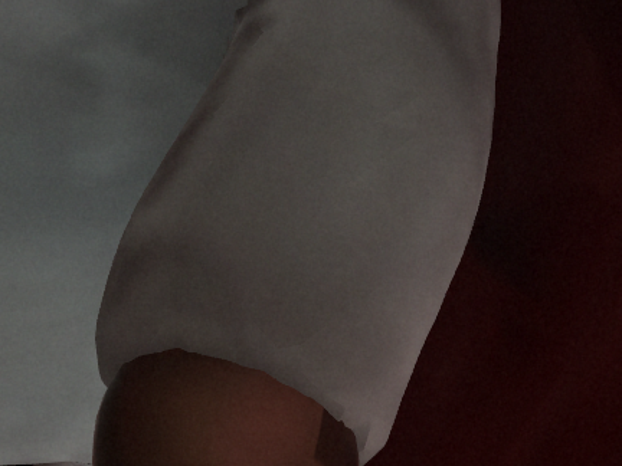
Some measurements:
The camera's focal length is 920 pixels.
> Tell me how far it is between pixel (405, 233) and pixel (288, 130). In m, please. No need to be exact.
0.02 m
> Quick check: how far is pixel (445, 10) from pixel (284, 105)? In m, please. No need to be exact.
0.04 m
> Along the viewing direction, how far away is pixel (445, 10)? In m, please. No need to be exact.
0.14 m
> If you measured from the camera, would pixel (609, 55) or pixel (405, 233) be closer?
Pixel (405, 233)
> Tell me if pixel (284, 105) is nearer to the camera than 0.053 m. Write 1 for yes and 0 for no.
0
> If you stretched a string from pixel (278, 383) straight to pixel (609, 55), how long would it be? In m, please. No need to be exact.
0.17 m
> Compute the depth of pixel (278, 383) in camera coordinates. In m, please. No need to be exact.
0.11 m
